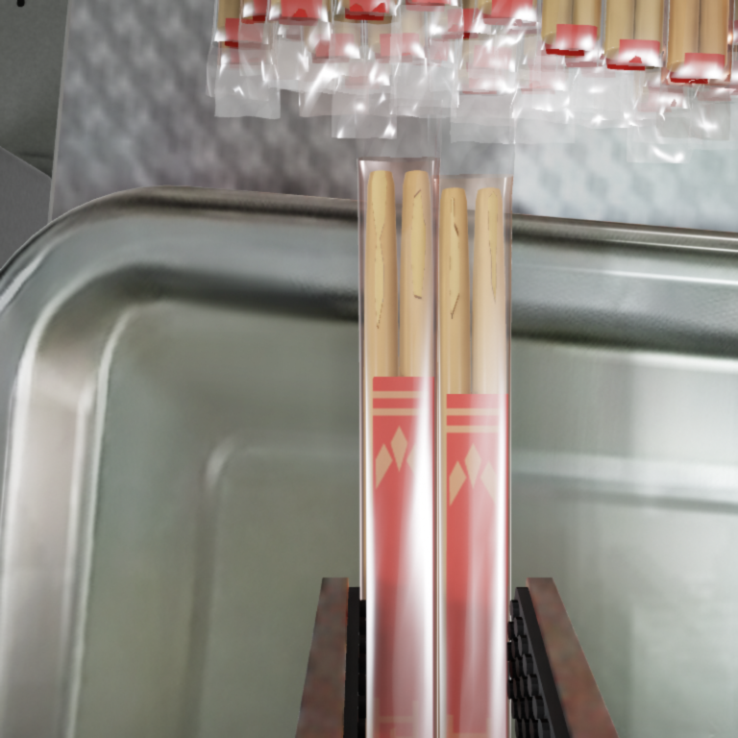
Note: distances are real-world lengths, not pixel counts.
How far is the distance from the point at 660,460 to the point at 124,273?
13.1 centimetres

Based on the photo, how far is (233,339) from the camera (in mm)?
174

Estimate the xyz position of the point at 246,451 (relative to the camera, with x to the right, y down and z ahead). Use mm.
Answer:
(-29, 19, 174)

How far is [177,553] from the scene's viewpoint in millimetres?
175

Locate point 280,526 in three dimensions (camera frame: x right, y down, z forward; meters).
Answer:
(-0.021, 0.037, 0.175)

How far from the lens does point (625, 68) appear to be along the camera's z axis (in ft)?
0.527

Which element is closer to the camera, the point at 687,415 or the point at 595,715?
the point at 595,715

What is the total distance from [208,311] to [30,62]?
81.2 cm

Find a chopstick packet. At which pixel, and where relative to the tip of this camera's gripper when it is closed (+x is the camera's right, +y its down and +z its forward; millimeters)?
(395, 217), offset (-7, -73, -1)

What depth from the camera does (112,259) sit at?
0.165 metres

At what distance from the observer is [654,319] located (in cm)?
16.9

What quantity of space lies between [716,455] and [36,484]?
15.7 cm

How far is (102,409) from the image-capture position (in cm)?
17.4

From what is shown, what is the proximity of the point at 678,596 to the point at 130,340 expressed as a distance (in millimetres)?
142

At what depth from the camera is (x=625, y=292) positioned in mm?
166

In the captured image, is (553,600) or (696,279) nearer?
(553,600)

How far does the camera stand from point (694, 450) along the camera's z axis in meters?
0.174

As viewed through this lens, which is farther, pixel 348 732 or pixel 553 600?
pixel 553 600
